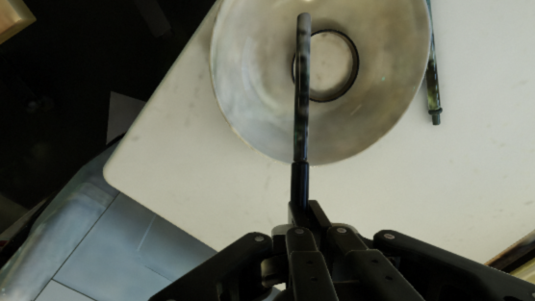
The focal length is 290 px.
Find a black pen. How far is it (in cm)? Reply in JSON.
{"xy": [297, 196], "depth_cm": 16.0}
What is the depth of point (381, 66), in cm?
21.3
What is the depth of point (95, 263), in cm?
31.6
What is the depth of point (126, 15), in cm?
102.1
